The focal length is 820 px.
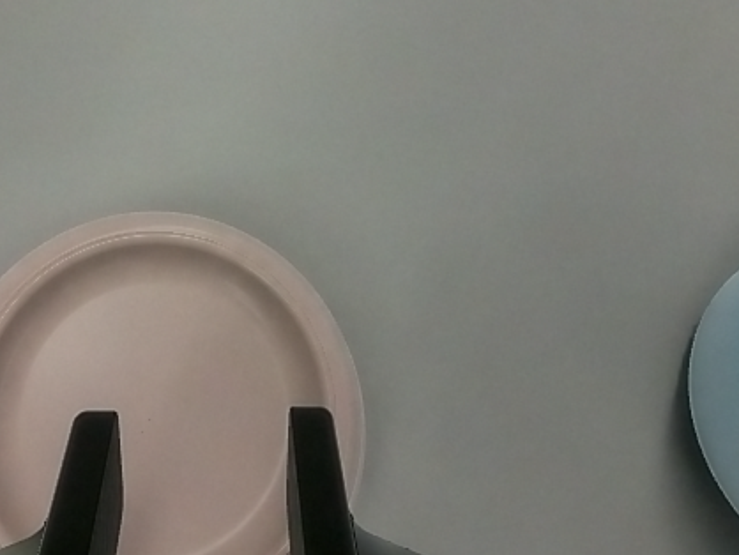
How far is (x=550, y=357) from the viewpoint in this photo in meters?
0.27

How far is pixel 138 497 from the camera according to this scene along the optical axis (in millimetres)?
182

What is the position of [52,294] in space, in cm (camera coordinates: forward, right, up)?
(18.6, -7.5, -0.4)

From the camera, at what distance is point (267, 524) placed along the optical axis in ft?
0.62

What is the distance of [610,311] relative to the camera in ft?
0.90

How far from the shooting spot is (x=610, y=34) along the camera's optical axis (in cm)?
29.8

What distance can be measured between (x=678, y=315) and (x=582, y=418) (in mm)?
47

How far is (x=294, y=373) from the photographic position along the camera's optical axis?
0.20 metres

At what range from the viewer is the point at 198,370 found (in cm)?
19.1

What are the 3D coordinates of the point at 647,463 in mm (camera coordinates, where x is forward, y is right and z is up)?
(265, 77, -52)

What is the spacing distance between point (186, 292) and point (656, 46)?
198mm

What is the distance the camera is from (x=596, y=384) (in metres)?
0.27

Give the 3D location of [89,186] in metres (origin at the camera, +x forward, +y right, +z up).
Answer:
(0.240, -0.086, 0.028)

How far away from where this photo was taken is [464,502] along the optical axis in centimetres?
24.8

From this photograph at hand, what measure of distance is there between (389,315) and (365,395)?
2.5 cm
